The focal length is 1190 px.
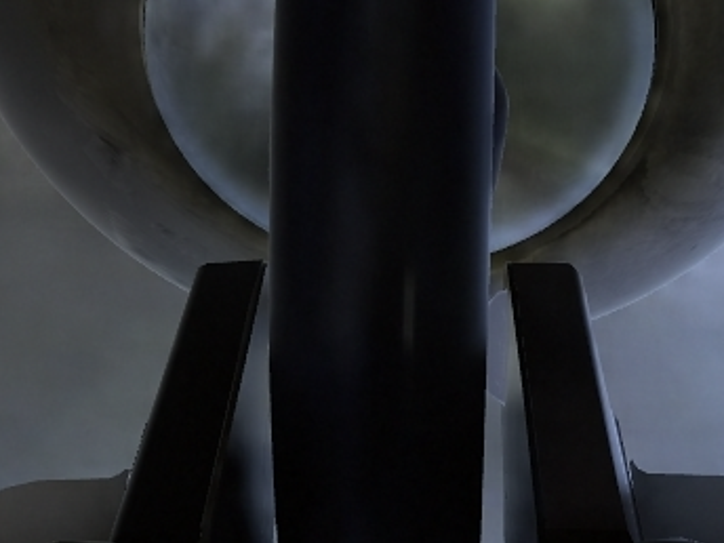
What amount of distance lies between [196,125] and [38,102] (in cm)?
3.5

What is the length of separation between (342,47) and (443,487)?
32mm

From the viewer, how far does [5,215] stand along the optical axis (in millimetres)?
336

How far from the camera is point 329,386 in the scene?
3.31 inches

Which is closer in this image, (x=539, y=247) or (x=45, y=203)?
(x=539, y=247)

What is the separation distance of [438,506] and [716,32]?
110 millimetres

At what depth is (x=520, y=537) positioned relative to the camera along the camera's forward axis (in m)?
0.092

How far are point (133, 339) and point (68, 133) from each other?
116 mm

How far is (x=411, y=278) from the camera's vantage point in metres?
0.082

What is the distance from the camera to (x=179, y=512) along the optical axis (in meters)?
0.081

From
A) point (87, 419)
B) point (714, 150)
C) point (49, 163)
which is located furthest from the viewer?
point (87, 419)

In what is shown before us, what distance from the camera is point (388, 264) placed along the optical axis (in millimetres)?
82

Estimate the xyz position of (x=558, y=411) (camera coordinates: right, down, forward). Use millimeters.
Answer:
(15, 10, 88)

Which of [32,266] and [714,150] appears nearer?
[714,150]

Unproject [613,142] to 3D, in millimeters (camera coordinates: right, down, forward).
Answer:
(38, -19, 177)

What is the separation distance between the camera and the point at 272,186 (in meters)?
0.086

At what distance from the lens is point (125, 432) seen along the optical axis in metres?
0.282

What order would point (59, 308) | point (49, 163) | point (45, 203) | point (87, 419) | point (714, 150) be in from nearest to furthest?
point (714, 150) < point (49, 163) < point (87, 419) < point (59, 308) < point (45, 203)

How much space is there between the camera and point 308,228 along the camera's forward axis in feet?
0.271

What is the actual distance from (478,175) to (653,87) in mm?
101

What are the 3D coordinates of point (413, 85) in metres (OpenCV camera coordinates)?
(0.004, -0.013, 0.081)

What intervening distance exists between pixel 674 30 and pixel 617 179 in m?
0.026

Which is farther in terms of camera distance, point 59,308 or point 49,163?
point 59,308
